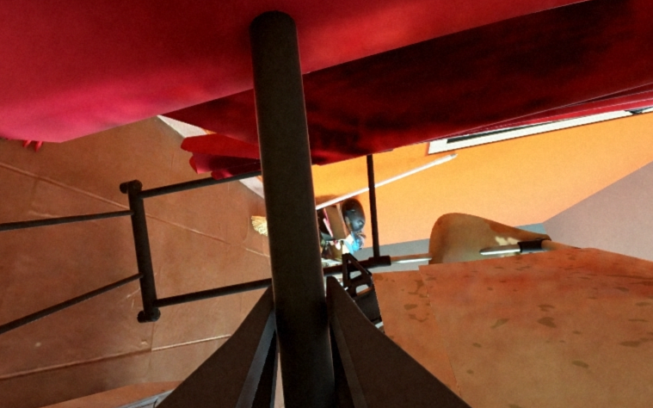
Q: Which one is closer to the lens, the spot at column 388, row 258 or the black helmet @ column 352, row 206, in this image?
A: spot at column 388, row 258
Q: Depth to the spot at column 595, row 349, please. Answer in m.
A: 0.228
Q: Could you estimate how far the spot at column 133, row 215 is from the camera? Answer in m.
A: 0.804
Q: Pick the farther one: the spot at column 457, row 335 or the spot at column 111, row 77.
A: spot at column 457, row 335
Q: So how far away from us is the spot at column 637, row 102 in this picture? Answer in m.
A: 0.515
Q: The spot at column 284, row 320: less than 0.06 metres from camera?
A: no
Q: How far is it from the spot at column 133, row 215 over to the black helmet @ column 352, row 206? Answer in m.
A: 1.444
